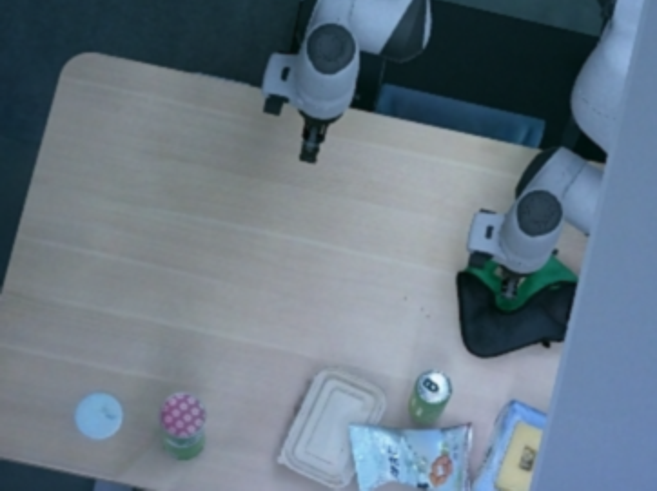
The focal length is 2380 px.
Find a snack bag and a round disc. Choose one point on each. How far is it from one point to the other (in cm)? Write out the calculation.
Snack bag: pixel (441, 466), depth ≈ 375.8 cm
Round disc: pixel (100, 406), depth ≈ 374.9 cm
Gap in the image plane ≈ 54.7 cm
Depth gap = 375.8 - 374.9 = 0.9 cm
Straight-line distance = √(gap in the image plane² + depth gap²) = √(54.7² + 0.9²) = 54.7 cm
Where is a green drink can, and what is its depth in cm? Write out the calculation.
Pixel: (432, 403)
Opposite edges: (412, 389), (447, 403)
Size in pixels = √((447 - 412)² + (403 - 389)²) = 38 px
True size ≈ 5.9 cm
Distance = focal length · true size / size in pixels = 2380 · 5.9 / 38 = 369.5 cm
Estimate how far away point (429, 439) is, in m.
3.76
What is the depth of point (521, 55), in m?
4.72
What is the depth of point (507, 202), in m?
3.93
